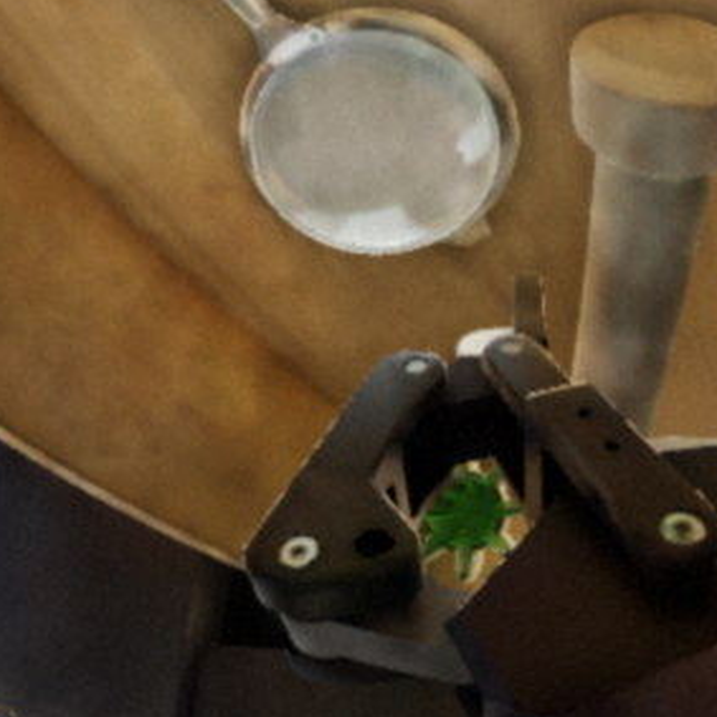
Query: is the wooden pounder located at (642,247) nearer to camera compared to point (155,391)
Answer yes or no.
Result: Yes.
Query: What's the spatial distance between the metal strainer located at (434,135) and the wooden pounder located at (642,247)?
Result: 2.2 inches.
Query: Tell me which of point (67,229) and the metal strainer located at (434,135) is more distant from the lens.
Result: Point (67,229).
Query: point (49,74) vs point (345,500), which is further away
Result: Point (49,74).
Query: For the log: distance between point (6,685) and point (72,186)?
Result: 10.9 inches.
